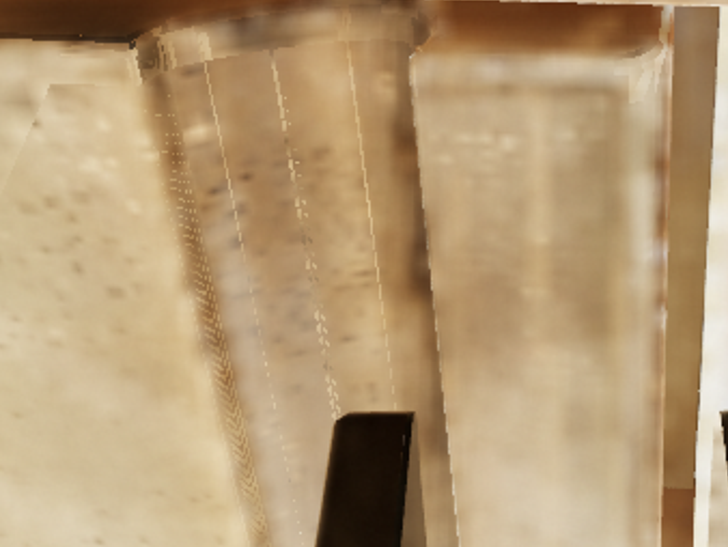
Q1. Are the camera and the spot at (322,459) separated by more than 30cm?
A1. no

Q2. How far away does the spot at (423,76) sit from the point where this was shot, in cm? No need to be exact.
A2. ~12cm

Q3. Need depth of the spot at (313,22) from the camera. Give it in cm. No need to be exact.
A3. ~13cm

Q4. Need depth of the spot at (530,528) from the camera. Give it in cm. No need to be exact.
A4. ~15cm

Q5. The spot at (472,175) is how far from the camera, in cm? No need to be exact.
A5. ~13cm

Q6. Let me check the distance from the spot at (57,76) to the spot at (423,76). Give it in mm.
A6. ~32mm

